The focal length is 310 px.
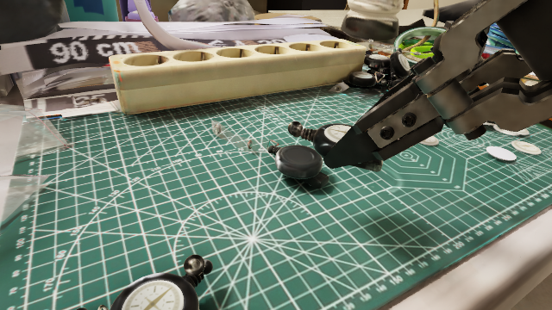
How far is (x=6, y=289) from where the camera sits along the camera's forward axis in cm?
13.6

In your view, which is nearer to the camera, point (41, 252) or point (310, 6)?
point (41, 252)

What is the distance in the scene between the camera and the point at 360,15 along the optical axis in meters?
0.484

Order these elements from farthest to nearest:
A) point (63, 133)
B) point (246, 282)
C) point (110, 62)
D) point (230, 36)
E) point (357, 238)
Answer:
1. point (230, 36)
2. point (110, 62)
3. point (63, 133)
4. point (357, 238)
5. point (246, 282)

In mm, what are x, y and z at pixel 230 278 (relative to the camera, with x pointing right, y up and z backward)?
(-21, -58, -147)

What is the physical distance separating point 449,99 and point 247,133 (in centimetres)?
18.7

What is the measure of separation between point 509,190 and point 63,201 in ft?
0.960

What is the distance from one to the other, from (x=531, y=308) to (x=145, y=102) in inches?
50.55

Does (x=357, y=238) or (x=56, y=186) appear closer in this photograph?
(x=357, y=238)

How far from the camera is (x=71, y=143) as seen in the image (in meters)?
0.240

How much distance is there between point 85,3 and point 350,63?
13.23 inches

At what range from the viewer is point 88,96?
0.304m

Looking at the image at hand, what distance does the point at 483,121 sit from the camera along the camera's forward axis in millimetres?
97

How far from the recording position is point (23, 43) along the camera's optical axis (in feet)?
0.970

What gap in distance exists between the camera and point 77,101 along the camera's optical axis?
29.5 cm

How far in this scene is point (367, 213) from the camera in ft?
0.625

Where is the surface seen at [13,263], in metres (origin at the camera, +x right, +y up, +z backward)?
(-0.124, -0.051, -0.147)

